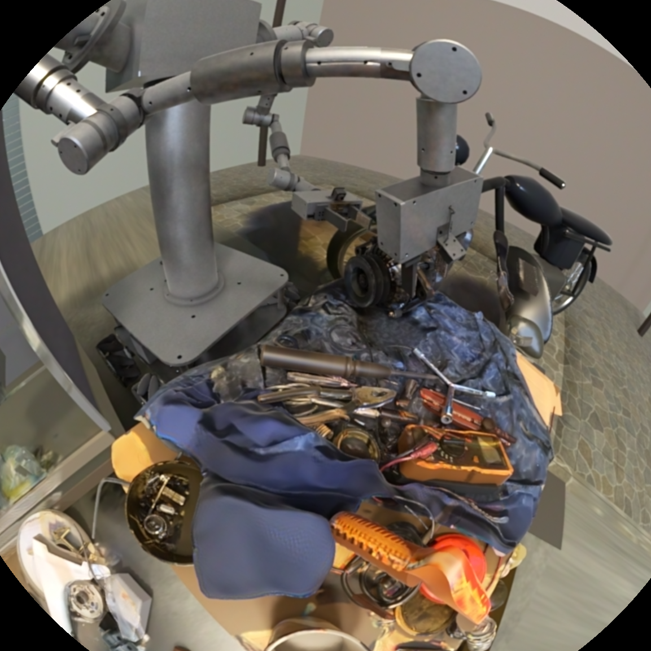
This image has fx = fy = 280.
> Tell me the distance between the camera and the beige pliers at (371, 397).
14.0 inches
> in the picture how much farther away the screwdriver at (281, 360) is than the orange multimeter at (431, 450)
4.4 inches
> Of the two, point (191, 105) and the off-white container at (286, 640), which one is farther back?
point (191, 105)
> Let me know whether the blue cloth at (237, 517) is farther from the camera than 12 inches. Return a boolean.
false
